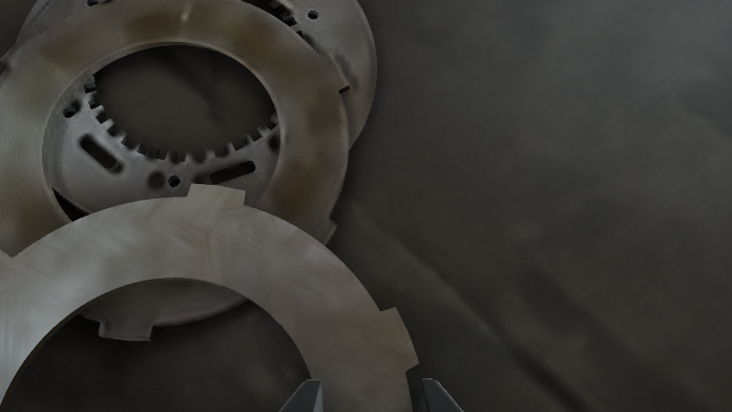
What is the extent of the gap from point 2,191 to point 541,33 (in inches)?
6.03

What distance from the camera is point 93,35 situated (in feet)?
0.539

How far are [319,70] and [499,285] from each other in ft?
0.245

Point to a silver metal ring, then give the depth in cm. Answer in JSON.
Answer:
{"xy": [229, 247], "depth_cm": 12.4}

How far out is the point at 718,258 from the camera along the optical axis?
155mm

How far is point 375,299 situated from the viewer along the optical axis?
148mm

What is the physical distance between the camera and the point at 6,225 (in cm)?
14.5

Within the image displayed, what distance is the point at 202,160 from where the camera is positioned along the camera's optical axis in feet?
0.512

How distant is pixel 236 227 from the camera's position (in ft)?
0.413

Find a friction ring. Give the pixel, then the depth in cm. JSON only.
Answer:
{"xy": [2, 138], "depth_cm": 15.3}

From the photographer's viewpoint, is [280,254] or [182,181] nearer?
[280,254]

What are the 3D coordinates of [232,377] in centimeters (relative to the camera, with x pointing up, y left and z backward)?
(-4.0, 3.1, -14.0)

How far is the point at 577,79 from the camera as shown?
172 mm

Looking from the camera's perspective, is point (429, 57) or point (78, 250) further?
point (429, 57)

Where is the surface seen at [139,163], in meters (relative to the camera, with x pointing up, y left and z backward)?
(0.011, 0.059, -0.155)

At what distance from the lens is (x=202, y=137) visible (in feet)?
0.527

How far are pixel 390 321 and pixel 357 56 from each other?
8.2cm

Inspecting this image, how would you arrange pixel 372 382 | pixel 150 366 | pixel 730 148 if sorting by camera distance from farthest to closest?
1. pixel 730 148
2. pixel 150 366
3. pixel 372 382

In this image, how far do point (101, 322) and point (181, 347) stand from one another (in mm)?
19
